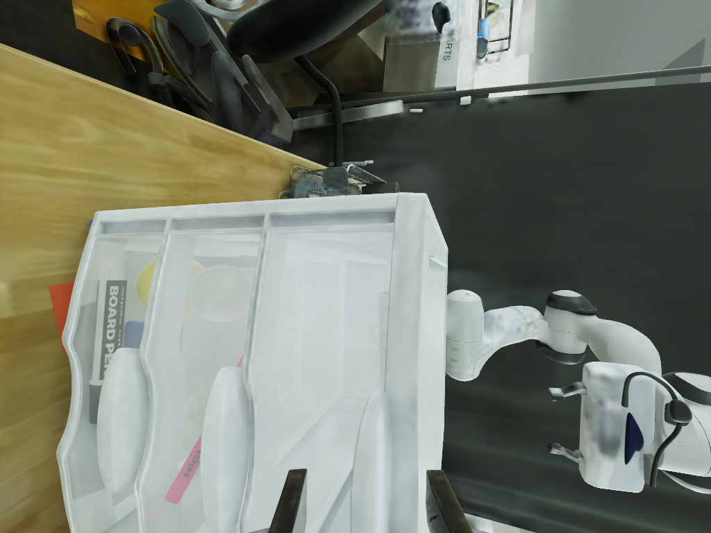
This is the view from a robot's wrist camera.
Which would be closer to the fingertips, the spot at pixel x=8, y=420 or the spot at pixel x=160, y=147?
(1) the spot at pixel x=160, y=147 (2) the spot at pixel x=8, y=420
(2) the spot at pixel x=8, y=420
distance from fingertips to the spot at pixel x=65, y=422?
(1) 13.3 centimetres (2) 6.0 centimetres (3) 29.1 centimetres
(3) 29.1 centimetres
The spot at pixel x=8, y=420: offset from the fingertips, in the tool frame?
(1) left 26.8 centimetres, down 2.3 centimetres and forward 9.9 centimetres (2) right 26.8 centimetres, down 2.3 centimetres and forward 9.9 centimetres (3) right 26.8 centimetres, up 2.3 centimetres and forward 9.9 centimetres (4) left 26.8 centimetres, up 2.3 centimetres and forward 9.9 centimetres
(1) left 26.8 centimetres, down 2.3 centimetres and forward 9.9 centimetres
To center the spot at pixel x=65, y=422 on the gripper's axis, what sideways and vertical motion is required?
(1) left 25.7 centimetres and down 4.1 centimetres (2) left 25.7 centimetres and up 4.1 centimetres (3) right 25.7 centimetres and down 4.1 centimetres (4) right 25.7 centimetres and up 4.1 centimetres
(1) left 25.7 centimetres and down 4.1 centimetres
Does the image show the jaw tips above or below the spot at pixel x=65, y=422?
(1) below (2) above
(1) below
